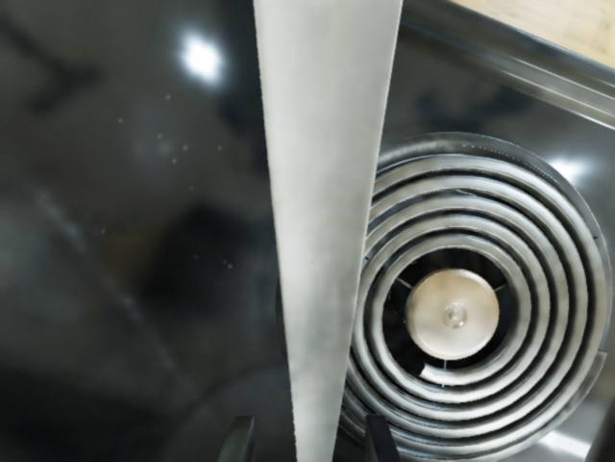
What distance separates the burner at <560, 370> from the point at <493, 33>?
20.9 centimetres
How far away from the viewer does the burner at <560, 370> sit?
14.8 centimetres
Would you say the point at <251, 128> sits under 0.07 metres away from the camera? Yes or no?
No
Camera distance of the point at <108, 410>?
16.3 centimetres
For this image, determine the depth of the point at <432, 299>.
14.6 centimetres
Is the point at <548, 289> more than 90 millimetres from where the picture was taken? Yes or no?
Yes
